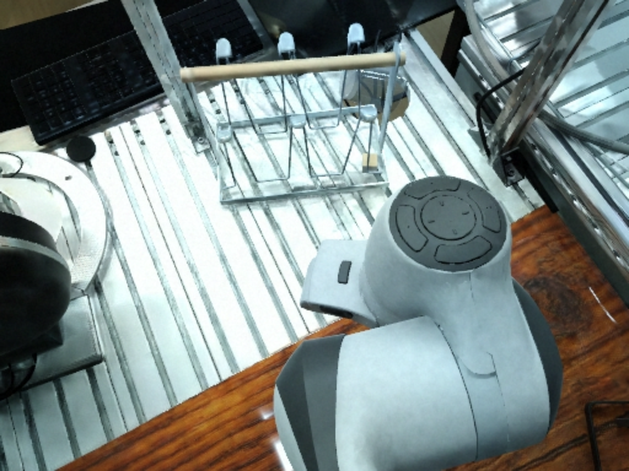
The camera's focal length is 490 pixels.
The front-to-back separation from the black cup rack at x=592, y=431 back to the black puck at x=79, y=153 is 0.16 m.
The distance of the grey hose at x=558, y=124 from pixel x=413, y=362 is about 0.44 m.
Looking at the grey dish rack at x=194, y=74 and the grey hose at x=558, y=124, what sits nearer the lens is the grey dish rack.
